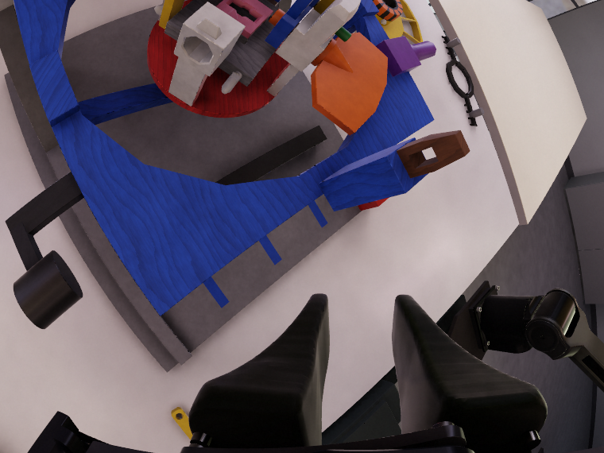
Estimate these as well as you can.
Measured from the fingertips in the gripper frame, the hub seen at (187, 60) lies 8.6 cm to the left, 10.6 cm up and 5.2 cm forward.
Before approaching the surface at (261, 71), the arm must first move 6.6 cm to the left and 10.7 cm up.
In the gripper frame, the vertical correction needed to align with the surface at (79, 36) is 18.8 cm up.
